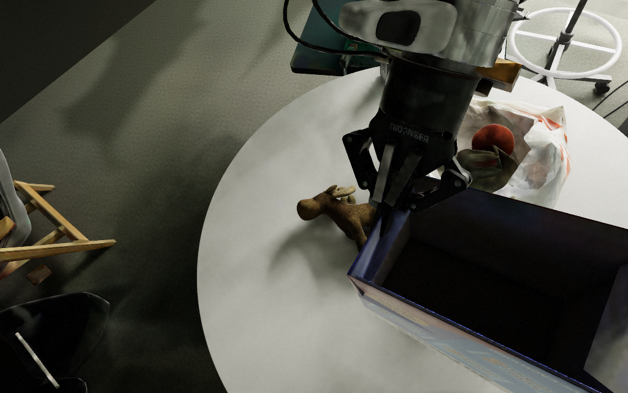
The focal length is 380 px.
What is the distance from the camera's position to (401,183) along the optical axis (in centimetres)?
35.4

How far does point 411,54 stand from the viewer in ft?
1.00

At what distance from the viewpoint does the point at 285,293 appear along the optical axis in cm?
71.7

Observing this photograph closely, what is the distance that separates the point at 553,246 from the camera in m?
0.42

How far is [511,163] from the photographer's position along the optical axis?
2.321 feet

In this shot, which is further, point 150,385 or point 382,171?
point 150,385

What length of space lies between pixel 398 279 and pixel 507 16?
0.40 m

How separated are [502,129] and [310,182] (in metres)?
0.39

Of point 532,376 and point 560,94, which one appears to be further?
point 560,94

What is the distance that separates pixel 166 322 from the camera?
1835 mm

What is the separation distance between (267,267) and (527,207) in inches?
19.58

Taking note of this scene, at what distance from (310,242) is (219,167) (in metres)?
1.60

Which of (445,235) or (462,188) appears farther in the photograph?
(445,235)

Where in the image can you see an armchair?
(17,226)

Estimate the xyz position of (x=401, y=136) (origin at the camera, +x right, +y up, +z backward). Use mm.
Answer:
(81, 56, -349)

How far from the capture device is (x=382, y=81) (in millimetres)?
934

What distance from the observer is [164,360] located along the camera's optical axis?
175.1cm

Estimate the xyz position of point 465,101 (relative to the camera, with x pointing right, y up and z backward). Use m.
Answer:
(0.124, 0.078, -0.310)
